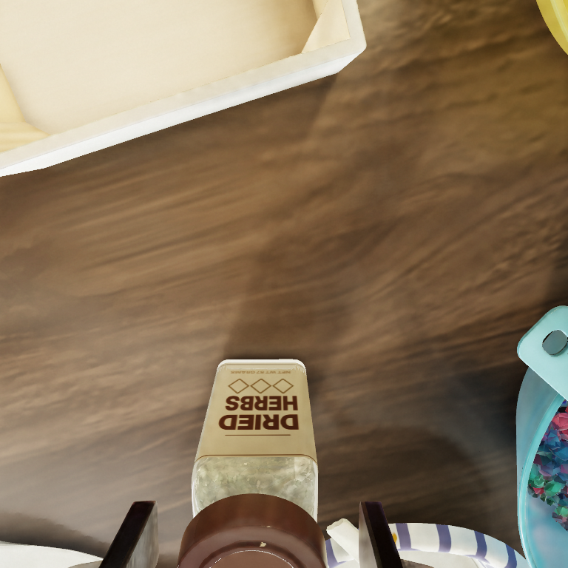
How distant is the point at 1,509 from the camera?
263 mm

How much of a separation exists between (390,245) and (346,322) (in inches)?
1.62

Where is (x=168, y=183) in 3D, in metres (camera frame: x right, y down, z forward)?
(-0.049, -0.043, 0.213)

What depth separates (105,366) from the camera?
0.239m

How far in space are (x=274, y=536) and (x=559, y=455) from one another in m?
0.138

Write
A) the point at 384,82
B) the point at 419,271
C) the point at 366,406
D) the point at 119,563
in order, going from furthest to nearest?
1. the point at 366,406
2. the point at 419,271
3. the point at 384,82
4. the point at 119,563

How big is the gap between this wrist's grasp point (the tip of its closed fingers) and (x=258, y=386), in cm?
5.5

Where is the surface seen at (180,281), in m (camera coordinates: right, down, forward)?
(-0.047, -0.001, 0.227)

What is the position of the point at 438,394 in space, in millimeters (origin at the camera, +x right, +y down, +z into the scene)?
(76, 55, 246)

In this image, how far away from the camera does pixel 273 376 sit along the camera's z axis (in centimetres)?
22.1

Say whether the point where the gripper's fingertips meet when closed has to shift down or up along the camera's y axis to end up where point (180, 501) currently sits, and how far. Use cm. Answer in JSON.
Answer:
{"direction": "down", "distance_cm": 3.6}

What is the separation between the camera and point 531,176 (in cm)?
21.5

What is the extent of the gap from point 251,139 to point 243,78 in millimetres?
65

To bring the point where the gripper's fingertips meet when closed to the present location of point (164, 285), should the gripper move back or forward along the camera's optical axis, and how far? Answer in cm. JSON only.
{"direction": "forward", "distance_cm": 5.7}

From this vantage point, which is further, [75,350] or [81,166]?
[75,350]

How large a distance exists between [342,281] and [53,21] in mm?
156

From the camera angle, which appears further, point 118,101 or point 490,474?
point 490,474

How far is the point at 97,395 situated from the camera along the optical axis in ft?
0.798

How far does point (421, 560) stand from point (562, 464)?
0.358ft

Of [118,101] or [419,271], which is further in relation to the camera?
[419,271]

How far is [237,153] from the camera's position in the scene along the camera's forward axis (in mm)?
210

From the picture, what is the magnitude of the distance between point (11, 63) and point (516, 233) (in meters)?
0.221

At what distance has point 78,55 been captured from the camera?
194 mm

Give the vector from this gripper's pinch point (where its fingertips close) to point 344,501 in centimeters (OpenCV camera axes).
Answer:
(4.1, 3.6, 9.5)

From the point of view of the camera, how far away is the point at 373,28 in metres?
0.197

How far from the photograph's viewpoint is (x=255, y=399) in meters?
0.202

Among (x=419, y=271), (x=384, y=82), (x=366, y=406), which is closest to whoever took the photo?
(x=384, y=82)
